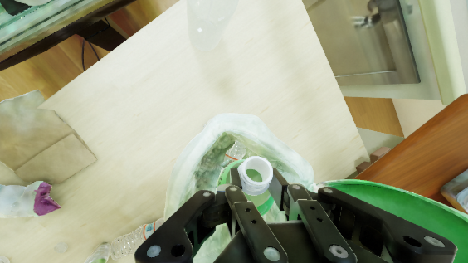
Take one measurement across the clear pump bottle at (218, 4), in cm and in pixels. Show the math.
True span ≈ 6.6 cm
Edge pixels: (186, 4), (238, 4)
Span in the image = 238 − 186 = 52 px
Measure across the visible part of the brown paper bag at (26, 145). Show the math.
True span ≈ 17.3 cm
Edge pixels: (5, 165), (59, 116)
Span in the image = √((59 − 5)² + (165 − 116)²) = 73 px
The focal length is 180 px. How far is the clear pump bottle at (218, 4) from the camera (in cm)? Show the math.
Distance = focal length × true span / span in the image = 180 × 6.6 / 52 = 22.8 cm
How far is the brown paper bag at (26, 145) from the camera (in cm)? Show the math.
Distance = focal length × true span / span in the image = 180 × 17.3 / 73 = 42.7 cm
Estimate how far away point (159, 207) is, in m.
0.499
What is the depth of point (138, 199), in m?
0.484
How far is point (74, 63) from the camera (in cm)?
113.5
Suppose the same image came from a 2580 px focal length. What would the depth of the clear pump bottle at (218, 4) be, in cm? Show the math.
Distance = focal length × true span / span in the image = 2580 × 6.6 / 52 = 327.5 cm
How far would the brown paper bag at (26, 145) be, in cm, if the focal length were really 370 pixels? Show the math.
Distance = focal length × true span / span in the image = 370 × 17.3 / 73 = 87.7 cm
